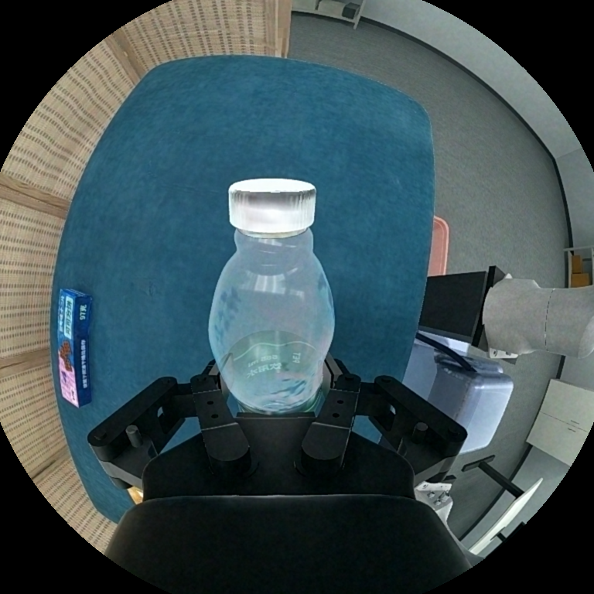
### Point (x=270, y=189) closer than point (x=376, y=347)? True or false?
True.

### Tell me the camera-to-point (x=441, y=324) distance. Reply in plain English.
Roughly 0.437 metres from the viewpoint.

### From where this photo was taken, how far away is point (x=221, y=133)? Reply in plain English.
Somewhere near 0.284 metres.

